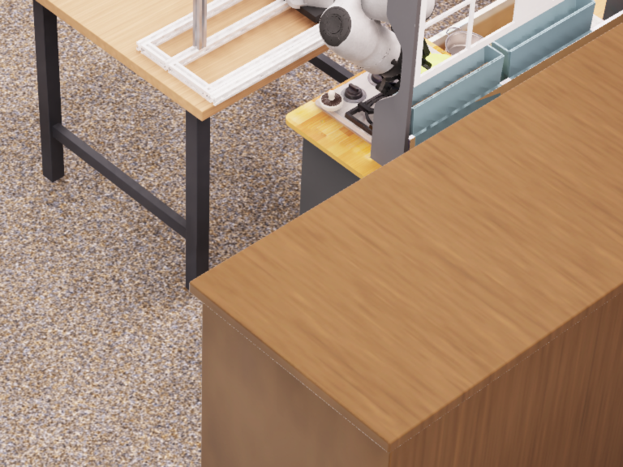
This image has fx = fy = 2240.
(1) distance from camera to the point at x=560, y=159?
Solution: It's 3.88 metres away.
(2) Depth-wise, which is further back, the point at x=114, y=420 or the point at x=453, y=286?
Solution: The point at x=114, y=420 is further.
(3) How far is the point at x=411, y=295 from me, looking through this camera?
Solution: I'd say 3.62 metres.
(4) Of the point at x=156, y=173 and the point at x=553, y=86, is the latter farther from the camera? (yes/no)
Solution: no
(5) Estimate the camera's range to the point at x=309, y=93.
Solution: It's roughly 5.18 metres from the lens.
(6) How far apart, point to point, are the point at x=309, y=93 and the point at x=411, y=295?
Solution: Approximately 1.62 metres.
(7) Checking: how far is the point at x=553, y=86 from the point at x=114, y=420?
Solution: Just about 1.11 metres.
